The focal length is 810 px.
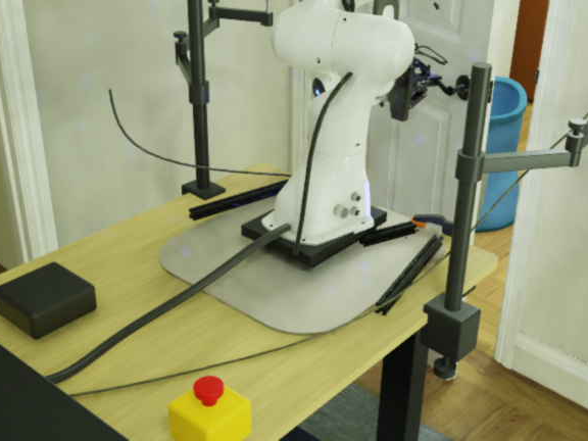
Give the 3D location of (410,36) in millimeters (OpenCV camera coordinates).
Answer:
(200, -315, 1383)

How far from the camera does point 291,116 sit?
9.232 ft

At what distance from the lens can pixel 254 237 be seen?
1509 millimetres

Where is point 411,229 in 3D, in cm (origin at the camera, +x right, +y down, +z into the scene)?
(23.2, 1.7, 159.0)

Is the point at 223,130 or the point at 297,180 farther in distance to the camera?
the point at 223,130

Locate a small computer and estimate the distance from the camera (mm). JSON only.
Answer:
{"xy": [16, 301], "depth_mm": 1289}

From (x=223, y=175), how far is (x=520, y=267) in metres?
0.996

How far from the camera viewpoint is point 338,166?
1481mm

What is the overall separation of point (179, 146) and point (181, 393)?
1419 millimetres

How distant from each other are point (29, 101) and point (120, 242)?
70.7 centimetres

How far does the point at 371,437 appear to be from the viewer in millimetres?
2219

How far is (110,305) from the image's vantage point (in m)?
1.373

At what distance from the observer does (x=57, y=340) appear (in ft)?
4.225

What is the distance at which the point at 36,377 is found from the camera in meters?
1.071

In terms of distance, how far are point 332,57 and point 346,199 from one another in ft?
0.866

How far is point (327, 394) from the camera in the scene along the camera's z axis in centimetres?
118.6

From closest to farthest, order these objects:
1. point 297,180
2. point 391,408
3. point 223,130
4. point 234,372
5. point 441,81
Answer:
point 234,372
point 297,180
point 391,408
point 441,81
point 223,130

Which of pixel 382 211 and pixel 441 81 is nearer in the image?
pixel 382 211
